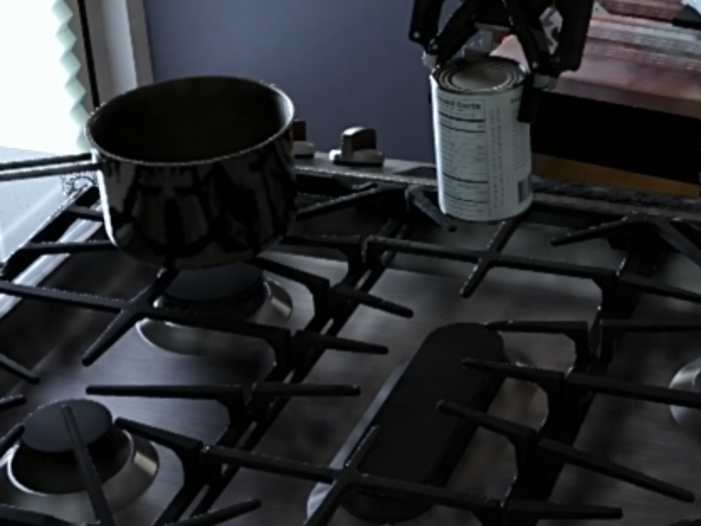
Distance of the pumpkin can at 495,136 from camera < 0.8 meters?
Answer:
No.
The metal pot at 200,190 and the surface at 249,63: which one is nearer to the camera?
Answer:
The metal pot at 200,190.
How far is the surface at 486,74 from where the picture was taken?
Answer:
1.27 meters.
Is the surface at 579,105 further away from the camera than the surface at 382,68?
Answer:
No.
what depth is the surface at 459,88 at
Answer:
1.25 meters.
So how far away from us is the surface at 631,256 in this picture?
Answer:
1.38 meters.
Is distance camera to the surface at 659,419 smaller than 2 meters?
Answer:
Yes.
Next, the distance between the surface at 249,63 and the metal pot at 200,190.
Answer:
1.63 meters.
